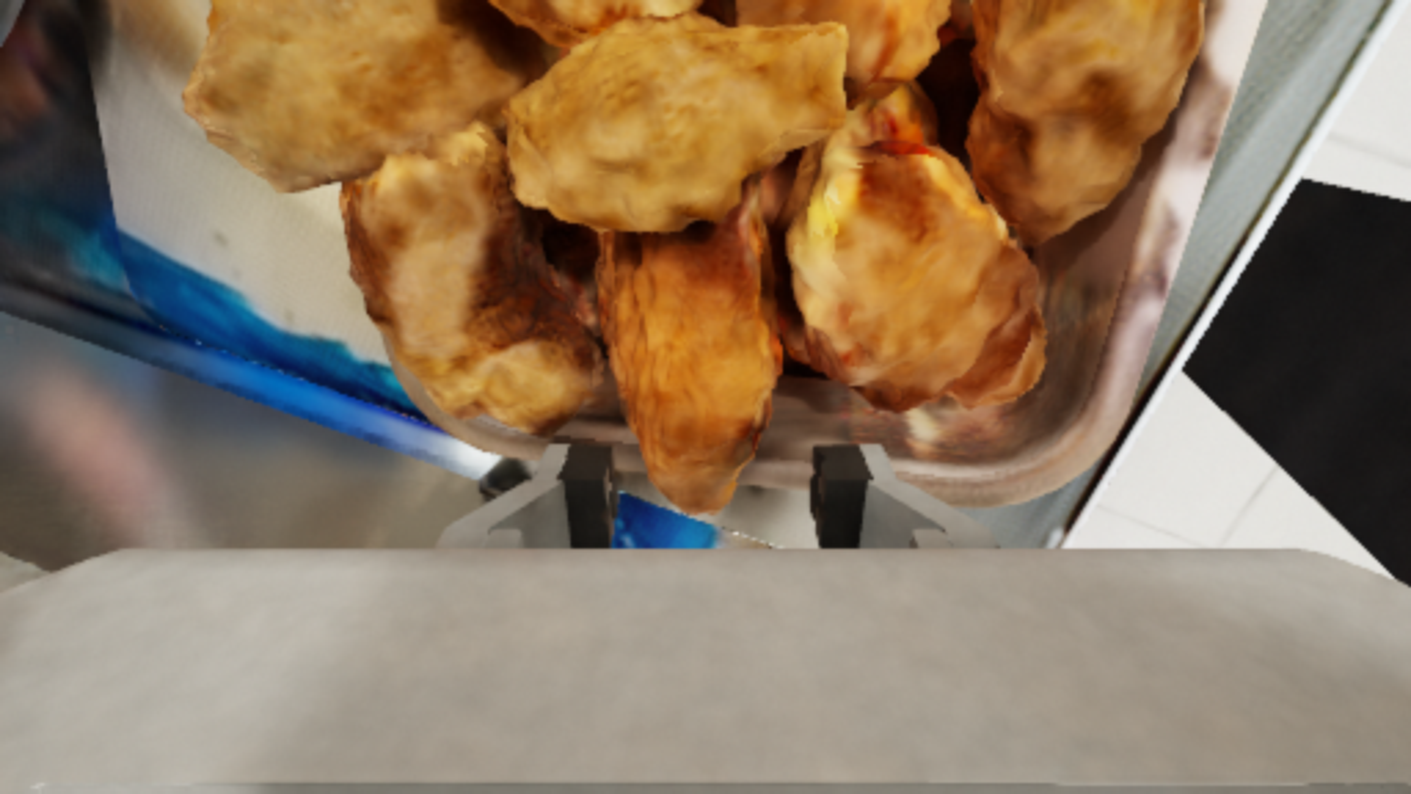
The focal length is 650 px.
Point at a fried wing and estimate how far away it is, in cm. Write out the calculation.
Location: (431, 274)
Edge pixels: (401, 154), (532, 434)
Apparent span = sqrt((532 - 401)^2 + (434 - 154)^2) = 309 px
True span: about 7.7 cm
Distance = focal length * true span / apparent span = 650 * 7.7 / 309 = 16.2 cm
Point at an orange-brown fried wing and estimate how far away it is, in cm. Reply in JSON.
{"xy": [701, 390], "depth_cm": 15.7}
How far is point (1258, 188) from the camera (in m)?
0.173
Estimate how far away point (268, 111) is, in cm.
12.7
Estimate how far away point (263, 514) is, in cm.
20.4
